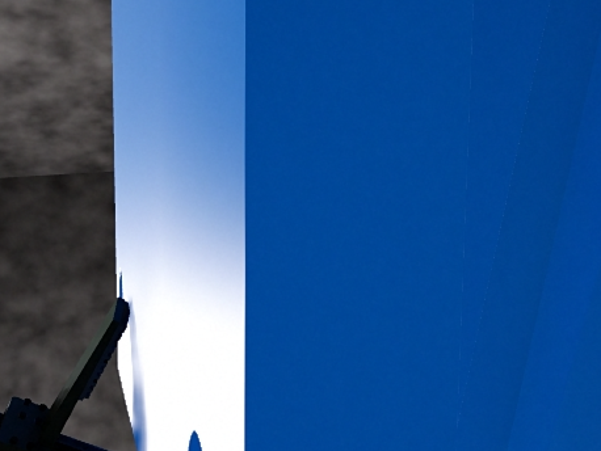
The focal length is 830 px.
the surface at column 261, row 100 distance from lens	12.3 cm
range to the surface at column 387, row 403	13.1 cm
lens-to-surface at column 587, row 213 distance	25.6 cm
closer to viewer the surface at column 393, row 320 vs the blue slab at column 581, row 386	the surface at column 393, row 320
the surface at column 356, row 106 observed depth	12.7 cm
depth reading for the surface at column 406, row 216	13.0 cm
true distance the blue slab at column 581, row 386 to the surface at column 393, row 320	17.4 cm
